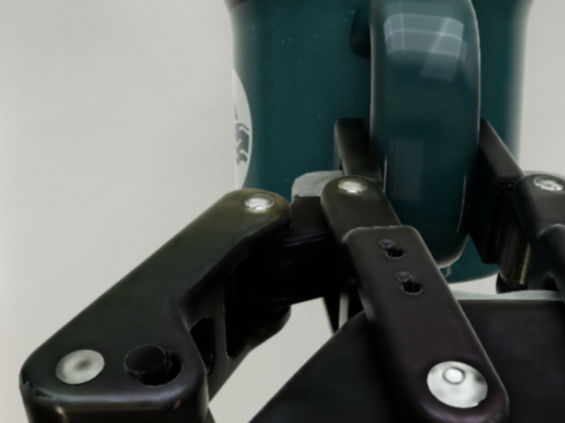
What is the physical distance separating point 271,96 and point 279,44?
0.050 feet

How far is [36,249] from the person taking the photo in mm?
342

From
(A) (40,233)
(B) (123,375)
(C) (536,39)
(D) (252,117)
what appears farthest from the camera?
(A) (40,233)

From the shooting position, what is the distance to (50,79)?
1.023 feet

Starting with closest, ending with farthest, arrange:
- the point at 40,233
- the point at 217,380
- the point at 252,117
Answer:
the point at 217,380 → the point at 252,117 → the point at 40,233

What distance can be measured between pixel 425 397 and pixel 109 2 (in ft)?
0.899

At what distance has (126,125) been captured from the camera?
12.54 inches

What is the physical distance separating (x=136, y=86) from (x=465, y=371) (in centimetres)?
26.7

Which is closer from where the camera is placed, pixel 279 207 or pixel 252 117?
pixel 279 207

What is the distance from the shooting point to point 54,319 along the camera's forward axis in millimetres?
356

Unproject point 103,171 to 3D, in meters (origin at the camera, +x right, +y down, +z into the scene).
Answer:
(-0.090, -0.020, 0.327)

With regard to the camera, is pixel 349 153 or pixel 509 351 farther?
pixel 349 153

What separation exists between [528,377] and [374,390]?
0.020 metres

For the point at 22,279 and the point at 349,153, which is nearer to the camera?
the point at 349,153

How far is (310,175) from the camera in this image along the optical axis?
0.141 metres

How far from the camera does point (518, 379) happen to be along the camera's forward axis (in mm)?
81

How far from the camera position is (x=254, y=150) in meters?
0.203

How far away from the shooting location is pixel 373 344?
87mm

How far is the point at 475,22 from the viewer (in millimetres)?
149

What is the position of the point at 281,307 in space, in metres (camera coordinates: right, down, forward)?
(0.000, 0.019, 0.126)

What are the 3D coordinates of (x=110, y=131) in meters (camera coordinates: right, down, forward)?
(-0.085, -0.040, 0.320)

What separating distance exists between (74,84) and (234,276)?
22.1 cm

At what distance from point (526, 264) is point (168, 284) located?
0.239 feet
